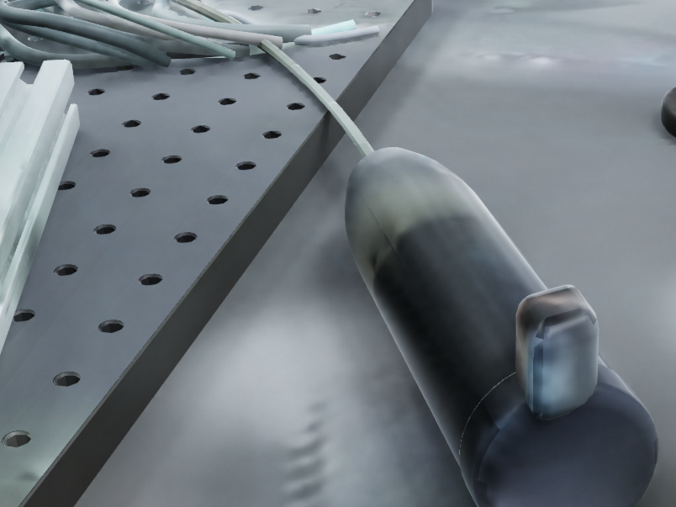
depth of the spot at pixel (105, 62): 0.525 m
range to the spot at pixel (660, 253): 0.414 m
camera-to-dark cylinder near (506, 374) distance: 0.291 m
